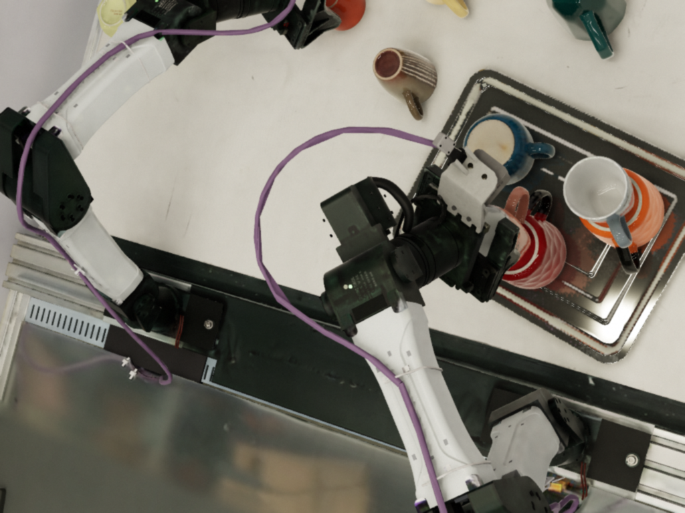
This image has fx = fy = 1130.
Let me know whether the brown mug seen at (x=419, y=77) is farther from the camera than 3m.
no
What is the distance between the camera and the spot at pixel (x=157, y=310) in meters? Leave out the unit.
1.56
Estimate, in the real 3D scene, the distance from the brown mug seen at (x=419, y=77) to the blue grey mug seen at (x=597, y=200). Answer in meters. Leave out the unit.
0.30
Please tell me the depth of the spot at pixel (x=21, y=481) as seen from the camera. Answer in meters. Leave out the unit.
1.73
Estimate depth: the blue grey mug seen at (x=597, y=200). Answer in meters. Leave out the unit.
1.30
How much distance lies between the spot at pixel (x=83, y=194) and the spot at pixel (x=157, y=310), point to point in meters? Leave out the unit.
0.29
